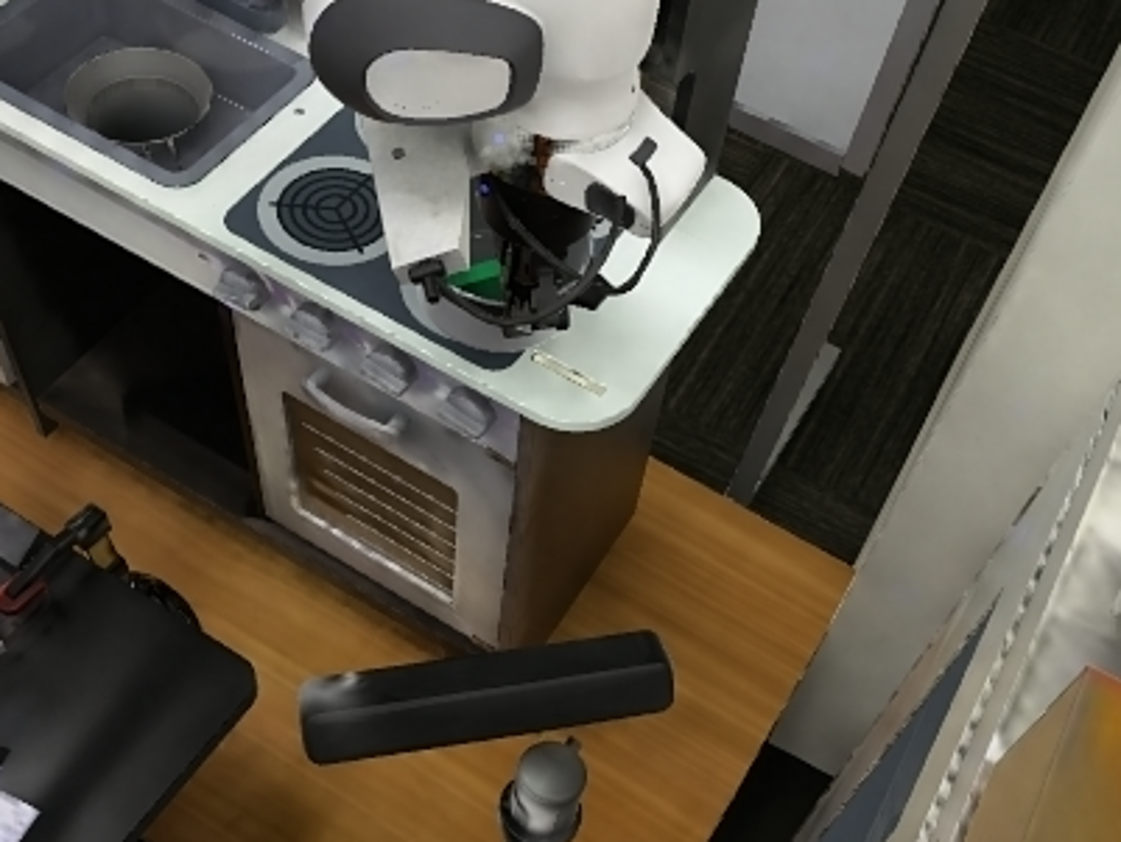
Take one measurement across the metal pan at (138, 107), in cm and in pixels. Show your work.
Physical size ≈ 11.1 cm
Edge pixels: (81, 66), (198, 124)
Size in the image = sqrt((198 - 81)^2 + (124 - 66)^2) = 131 px
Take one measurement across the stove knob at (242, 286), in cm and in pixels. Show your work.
Physical size ≈ 4.1 cm
Edge pixels: (220, 275), (268, 299)
Size in the image = sqrt((268 - 220)^2 + (299 - 275)^2) = 54 px
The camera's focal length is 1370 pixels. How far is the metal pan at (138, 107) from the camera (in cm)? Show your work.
Distance from the camera = focal length * physical size / size in the image = 1370 * 11.1 / 131 = 116.1 cm
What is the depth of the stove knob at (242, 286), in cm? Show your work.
Distance from the camera = focal length * physical size / size in the image = 1370 * 4.1 / 54 = 104.0 cm
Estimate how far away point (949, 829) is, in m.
0.654
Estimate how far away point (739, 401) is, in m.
2.115
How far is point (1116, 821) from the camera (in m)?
0.528
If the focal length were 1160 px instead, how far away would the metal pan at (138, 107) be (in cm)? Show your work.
Distance from the camera = focal length * physical size / size in the image = 1160 * 11.1 / 131 = 98.3 cm
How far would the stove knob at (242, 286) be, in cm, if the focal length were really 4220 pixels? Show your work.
Distance from the camera = focal length * physical size / size in the image = 4220 * 4.1 / 54 = 320.4 cm
